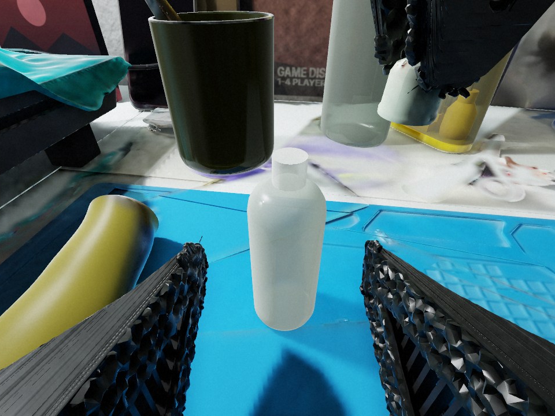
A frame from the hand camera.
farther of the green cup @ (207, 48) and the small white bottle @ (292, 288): The green cup.
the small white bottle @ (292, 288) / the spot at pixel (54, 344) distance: 7.0 centimeters.
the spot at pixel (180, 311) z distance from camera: 7.5 centimeters.
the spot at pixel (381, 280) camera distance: 8.6 centimeters.
